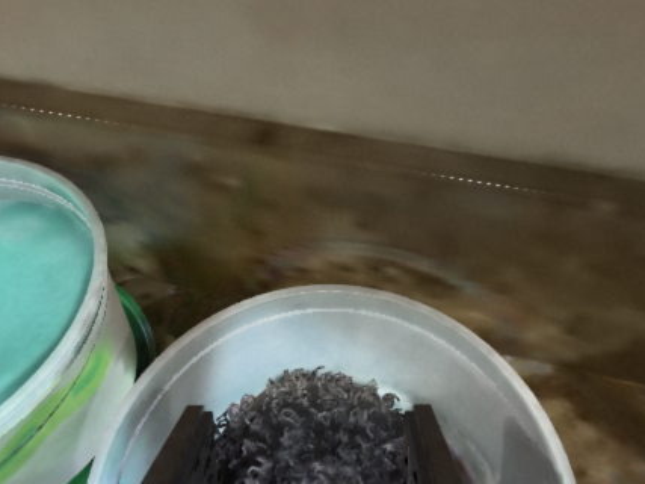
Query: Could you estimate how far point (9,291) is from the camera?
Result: 0.176 m
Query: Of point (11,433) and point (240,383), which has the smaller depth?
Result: point (11,433)
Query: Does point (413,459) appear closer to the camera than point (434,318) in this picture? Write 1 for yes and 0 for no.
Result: 1
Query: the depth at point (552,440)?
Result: 0.128 m
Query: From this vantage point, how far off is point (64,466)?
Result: 0.164 m
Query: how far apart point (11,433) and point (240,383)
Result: 0.066 m
